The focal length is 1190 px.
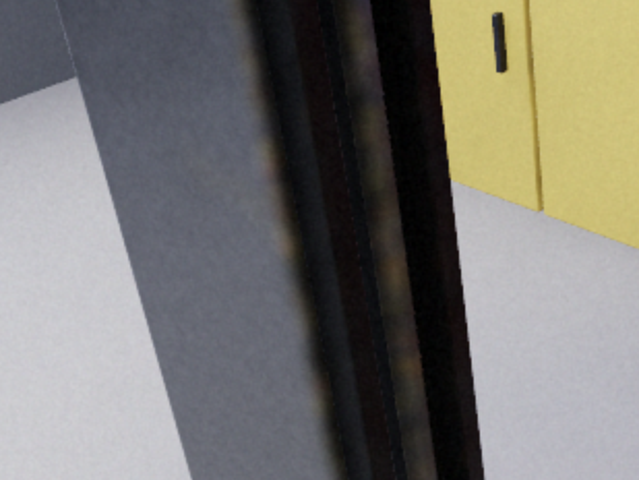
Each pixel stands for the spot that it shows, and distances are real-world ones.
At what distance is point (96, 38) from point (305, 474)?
7.95 inches

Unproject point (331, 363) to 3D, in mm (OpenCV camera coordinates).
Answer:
(5, 50, 487)

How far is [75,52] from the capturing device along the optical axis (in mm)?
482

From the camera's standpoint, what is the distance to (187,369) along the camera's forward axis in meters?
0.538

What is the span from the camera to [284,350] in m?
0.488

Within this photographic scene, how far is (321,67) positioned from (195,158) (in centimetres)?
6.6

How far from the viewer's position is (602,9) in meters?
1.768

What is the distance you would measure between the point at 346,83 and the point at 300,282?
0.257 ft

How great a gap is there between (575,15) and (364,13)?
1.442 meters

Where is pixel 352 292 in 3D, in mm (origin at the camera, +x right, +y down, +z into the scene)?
(13, 21, 471)

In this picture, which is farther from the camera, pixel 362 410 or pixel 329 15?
pixel 362 410

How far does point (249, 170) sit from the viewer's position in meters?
0.450

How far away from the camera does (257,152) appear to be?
1.453 ft

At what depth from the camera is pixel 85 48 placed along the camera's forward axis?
0.476m

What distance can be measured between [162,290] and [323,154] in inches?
4.66

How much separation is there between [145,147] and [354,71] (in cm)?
9.0

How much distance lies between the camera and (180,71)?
1.471 feet

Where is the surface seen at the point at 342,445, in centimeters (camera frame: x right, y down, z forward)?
(1.0, 8.8, 50.9)

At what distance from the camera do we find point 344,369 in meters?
0.484
